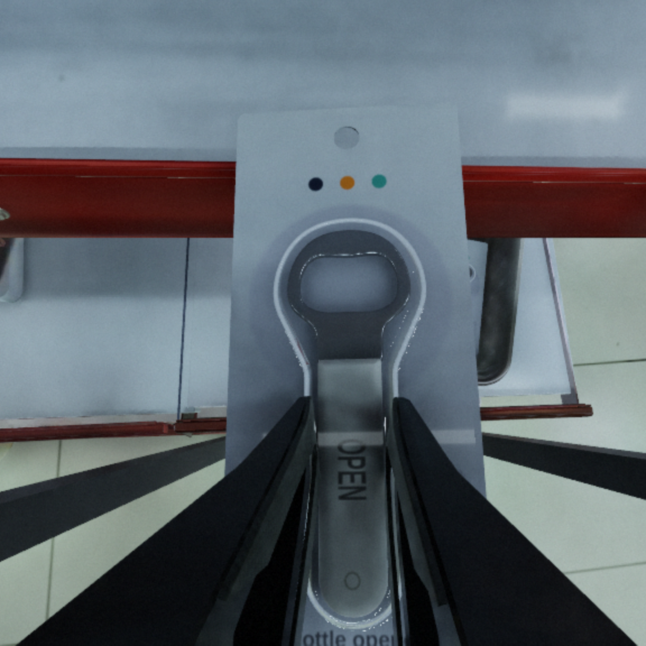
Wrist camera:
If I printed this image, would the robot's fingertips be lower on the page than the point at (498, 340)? Yes.
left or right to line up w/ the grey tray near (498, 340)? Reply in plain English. right
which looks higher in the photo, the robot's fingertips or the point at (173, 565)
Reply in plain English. In the photo, the robot's fingertips appear higher than the point at (173, 565).
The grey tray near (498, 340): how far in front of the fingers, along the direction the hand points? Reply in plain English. Something like 12.6 inches.
